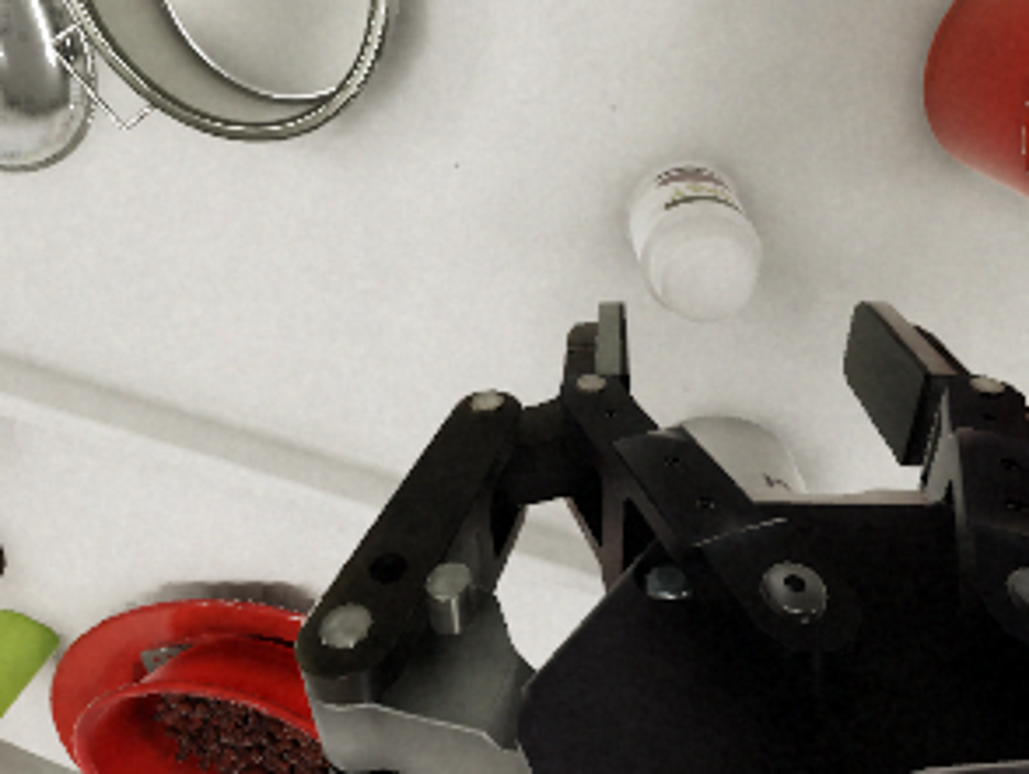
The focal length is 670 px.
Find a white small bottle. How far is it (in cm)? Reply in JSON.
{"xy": [701, 215], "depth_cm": 21.2}
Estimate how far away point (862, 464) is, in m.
0.319
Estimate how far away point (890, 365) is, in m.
0.143
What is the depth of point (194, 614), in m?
0.361
